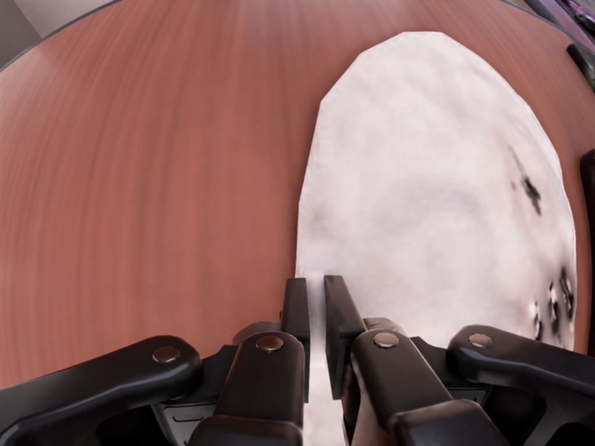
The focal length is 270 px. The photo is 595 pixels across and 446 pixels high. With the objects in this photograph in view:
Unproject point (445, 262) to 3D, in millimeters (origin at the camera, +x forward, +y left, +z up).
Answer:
(114, -70, -19)

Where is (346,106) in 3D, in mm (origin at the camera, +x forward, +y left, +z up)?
(137, -27, 64)

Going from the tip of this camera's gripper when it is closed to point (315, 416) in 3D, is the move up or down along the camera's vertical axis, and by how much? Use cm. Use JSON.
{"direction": "down", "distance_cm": 5.3}

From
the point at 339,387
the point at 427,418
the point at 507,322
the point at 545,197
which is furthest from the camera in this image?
the point at 545,197

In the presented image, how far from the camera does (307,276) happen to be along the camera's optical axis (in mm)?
91

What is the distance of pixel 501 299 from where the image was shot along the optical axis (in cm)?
10.8

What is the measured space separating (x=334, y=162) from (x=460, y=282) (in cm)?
8.4

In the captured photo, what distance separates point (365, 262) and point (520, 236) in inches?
3.91

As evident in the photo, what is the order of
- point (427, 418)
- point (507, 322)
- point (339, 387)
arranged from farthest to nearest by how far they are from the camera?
point (507, 322) → point (339, 387) → point (427, 418)

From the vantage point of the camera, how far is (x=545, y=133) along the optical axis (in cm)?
14.1

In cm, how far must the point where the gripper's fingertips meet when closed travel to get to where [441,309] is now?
6.3

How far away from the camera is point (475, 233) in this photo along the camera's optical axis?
0.385 ft

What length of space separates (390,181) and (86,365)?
0.13 metres

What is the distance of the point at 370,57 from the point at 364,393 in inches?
7.22

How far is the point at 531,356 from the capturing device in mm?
31

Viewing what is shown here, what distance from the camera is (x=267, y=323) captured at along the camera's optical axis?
0.06 metres

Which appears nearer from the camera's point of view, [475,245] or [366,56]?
[475,245]

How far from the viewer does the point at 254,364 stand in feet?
0.13

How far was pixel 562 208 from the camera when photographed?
4.82 inches

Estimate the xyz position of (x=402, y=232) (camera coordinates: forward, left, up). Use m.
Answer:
(0.117, -0.048, -0.004)

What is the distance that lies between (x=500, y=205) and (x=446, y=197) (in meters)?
0.04

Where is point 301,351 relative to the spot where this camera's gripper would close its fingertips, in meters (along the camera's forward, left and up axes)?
(-0.046, 0.005, 0.005)

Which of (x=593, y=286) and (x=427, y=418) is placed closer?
(x=427, y=418)

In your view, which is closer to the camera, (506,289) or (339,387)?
(339,387)

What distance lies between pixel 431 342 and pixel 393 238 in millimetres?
52

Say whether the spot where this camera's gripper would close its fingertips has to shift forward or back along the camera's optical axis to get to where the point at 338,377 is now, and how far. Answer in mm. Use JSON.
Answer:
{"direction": "back", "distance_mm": 37}

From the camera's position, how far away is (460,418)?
2.1 cm
